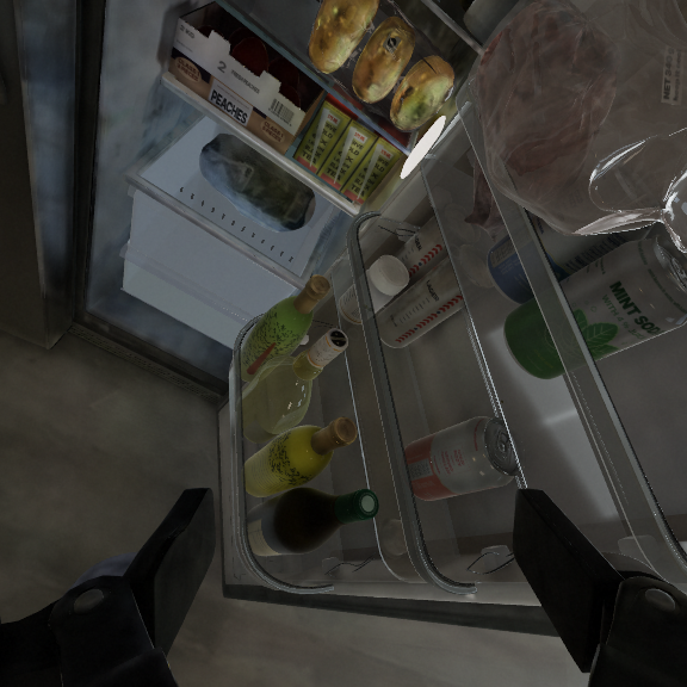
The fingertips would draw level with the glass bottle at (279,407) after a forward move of 39.5 cm.
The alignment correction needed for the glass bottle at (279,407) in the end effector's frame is 9.3 cm to the left and 10.0 cm down.
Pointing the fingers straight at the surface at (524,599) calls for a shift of 12.5 cm to the right and 16.4 cm down.
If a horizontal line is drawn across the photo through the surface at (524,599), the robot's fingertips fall above it.
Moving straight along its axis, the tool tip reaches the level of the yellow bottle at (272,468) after 35.1 cm.
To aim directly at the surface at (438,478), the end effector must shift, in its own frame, down.
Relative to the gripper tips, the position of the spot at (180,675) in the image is lower.
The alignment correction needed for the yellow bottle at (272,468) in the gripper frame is 9.7 cm to the left and 16.4 cm down.
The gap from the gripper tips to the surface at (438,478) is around 29.5 cm.
